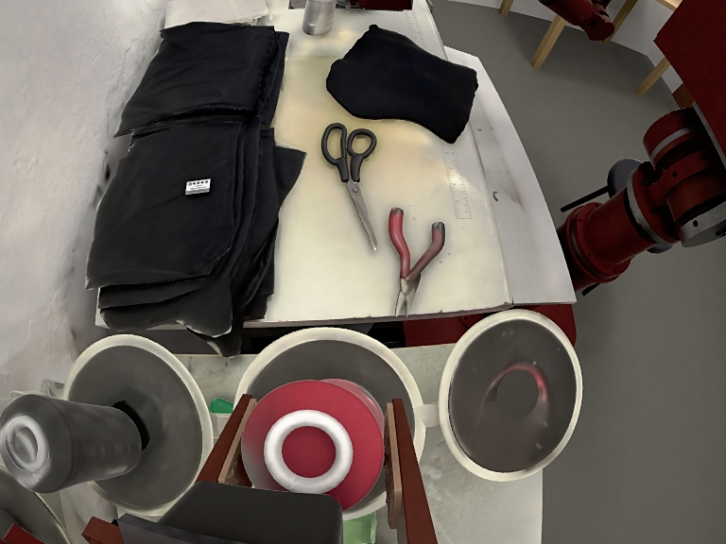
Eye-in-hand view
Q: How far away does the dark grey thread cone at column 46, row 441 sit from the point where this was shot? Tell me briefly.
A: Roughly 84 mm from the viewpoint.
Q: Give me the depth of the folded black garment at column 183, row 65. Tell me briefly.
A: 413 mm from the camera.
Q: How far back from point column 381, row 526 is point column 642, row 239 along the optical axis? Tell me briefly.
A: 70 mm.
